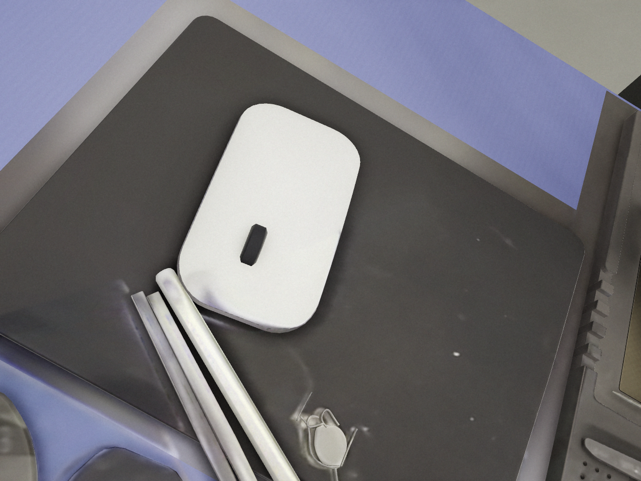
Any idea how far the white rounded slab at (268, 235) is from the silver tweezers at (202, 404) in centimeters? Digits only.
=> 6.8
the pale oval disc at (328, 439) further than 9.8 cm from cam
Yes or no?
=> yes
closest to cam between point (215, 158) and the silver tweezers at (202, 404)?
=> silver tweezers at (202, 404)
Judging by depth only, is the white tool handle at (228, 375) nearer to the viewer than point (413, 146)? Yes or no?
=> yes
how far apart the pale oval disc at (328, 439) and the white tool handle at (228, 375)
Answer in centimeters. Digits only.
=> 4.6
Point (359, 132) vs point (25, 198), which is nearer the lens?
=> point (25, 198)
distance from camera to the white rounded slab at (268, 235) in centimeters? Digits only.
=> 24.0
